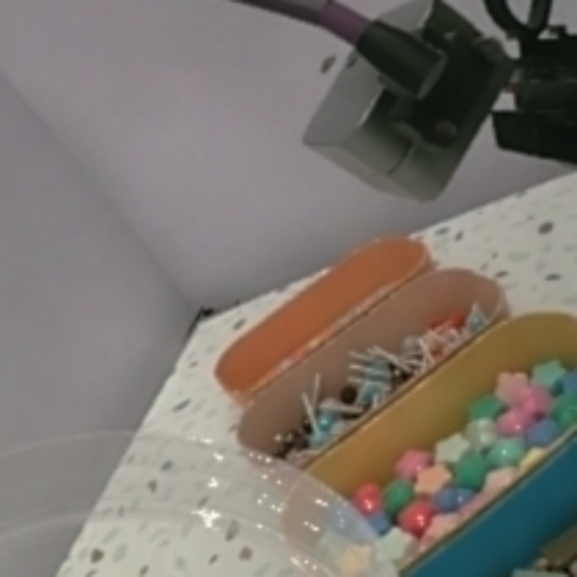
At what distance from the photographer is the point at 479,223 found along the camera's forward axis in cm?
57.7

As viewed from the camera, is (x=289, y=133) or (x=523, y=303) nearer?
(x=523, y=303)

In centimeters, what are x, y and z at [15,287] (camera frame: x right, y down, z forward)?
(-25.9, -0.8, 59.0)

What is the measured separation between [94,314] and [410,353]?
36.3cm

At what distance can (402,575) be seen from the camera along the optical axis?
0.810ft

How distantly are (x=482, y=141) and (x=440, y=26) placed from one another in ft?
1.754

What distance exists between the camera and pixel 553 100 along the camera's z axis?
0.156m

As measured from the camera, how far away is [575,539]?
250 millimetres

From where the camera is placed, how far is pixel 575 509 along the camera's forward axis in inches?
10.26

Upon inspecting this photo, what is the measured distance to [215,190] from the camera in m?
0.728

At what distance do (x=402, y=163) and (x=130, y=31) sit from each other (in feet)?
1.952

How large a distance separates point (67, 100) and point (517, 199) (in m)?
0.486

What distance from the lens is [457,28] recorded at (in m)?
0.131

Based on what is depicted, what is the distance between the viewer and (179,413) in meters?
0.585

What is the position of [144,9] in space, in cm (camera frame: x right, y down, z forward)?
(-13.5, -29.4, 63.1)
